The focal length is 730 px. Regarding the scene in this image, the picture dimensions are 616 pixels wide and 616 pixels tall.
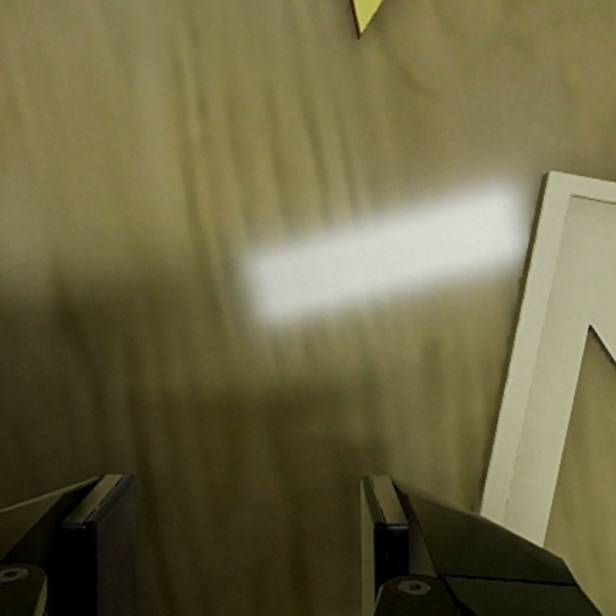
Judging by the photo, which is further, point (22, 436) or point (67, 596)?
point (22, 436)

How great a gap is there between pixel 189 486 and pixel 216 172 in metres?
0.062

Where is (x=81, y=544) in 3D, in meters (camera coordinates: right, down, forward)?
(-0.029, 0.030, 0.093)

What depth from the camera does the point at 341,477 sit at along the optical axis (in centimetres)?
14.4

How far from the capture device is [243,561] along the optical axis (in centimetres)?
14.5

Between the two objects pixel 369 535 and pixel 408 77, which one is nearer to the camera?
pixel 369 535

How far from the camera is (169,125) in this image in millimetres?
140

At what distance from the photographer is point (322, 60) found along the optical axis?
0.140 meters

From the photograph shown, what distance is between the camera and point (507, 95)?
0.140 m

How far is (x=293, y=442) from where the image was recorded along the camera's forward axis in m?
0.144

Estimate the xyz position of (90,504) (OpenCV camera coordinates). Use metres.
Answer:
(-0.030, 0.027, 0.100)

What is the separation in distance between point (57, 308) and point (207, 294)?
1.17 inches

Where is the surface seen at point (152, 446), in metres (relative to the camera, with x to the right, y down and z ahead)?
(-0.031, 0.027, 0.144)

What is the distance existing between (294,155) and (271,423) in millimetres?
53

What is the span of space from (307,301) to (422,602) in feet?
0.265

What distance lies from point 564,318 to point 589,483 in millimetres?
34

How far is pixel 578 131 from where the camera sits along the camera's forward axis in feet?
0.460

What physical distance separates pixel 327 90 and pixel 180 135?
30mm

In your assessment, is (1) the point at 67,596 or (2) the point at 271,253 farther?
(2) the point at 271,253

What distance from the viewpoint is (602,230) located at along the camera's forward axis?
0.455 feet

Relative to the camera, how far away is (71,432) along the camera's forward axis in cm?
14.4
